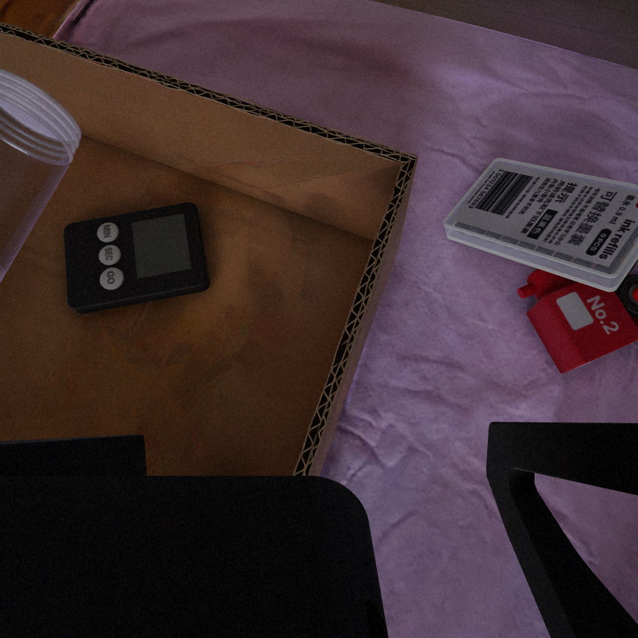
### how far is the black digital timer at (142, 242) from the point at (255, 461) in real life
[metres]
0.117 m

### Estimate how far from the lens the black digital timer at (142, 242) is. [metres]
0.248 m

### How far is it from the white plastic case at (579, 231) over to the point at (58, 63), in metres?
0.240 m

